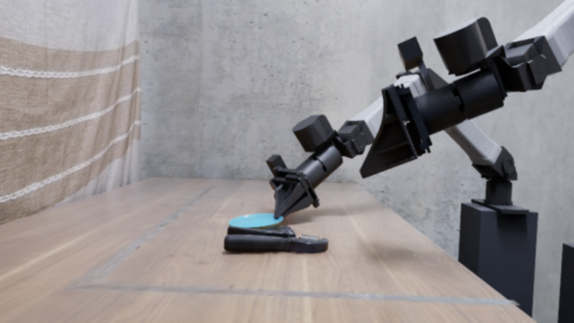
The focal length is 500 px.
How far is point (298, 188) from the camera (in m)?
0.940
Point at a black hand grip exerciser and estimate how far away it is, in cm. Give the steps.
Pixel: (276, 240)
Edges: (224, 238), (328, 240)
Span in the image = √((328 - 224)² + (240 - 238)²) = 104 px
Real span ≈ 15.9 cm
Distance = focal length × real span / span in the image = 500 × 15.9 / 104 = 76.4 cm
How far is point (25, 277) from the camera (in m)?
0.565
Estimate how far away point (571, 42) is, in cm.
68.7
